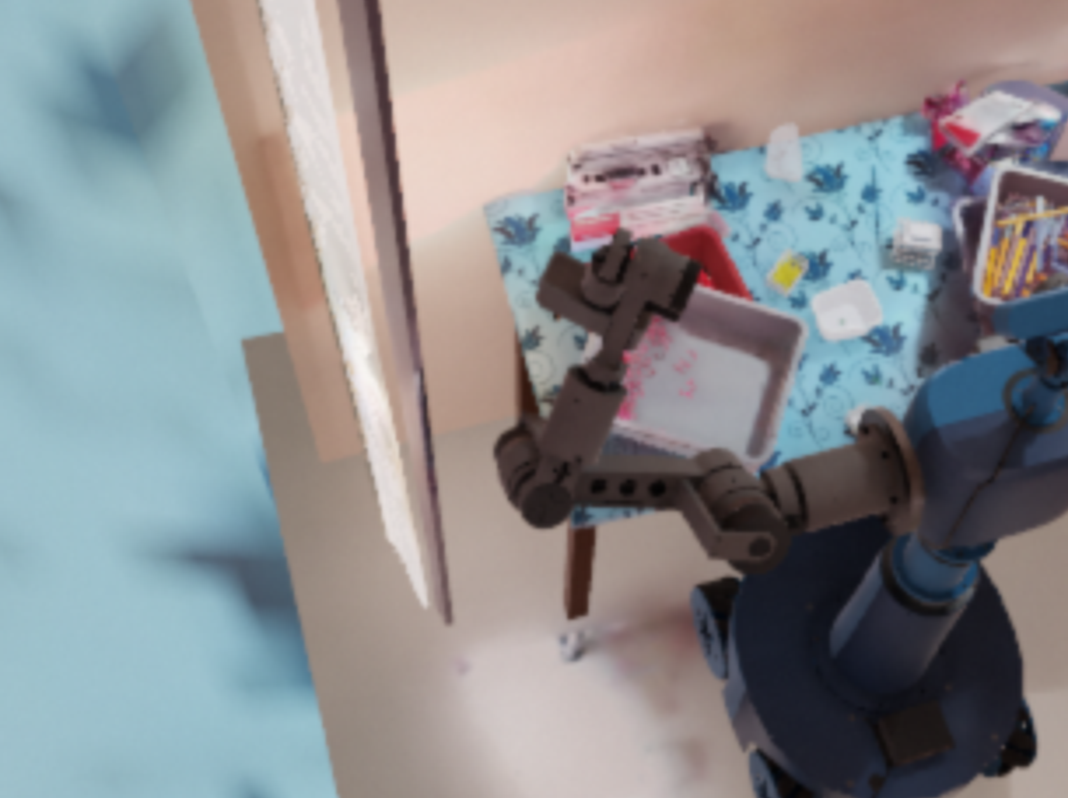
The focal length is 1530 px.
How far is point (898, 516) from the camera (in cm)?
192.4
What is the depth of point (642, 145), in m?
2.39
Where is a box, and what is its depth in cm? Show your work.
Location: (593, 187)
Opposite edges: (578, 182), (710, 165)
Apparent size = sqrt((710 - 578)**2 + (182 - 165)**2) = 133 px
Actual size ~ 21.3 cm
Depth = focal length * actual size / apparent size = 1530 * 21.3 / 133 = 245.0 cm
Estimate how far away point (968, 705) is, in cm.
274.9
